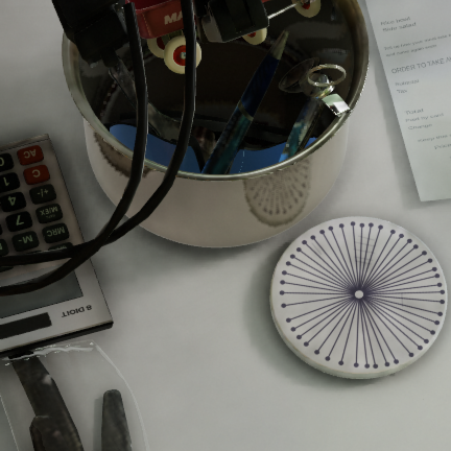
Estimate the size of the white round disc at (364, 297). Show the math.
Physical size ≈ 10.2 cm
Edges: (270, 297), (446, 297)
Size in the image = 446 - 270 = 176 px
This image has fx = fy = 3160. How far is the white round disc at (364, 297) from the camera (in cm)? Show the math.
Distance = focal length * physical size / size in the image = 3160 * 10.2 / 176 = 183.1 cm
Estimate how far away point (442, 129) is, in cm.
189.5
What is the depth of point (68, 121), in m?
1.89
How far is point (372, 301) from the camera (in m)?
1.83
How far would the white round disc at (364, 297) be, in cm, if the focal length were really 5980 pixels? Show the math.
Distance = focal length * physical size / size in the image = 5980 * 10.2 / 176 = 346.6 cm
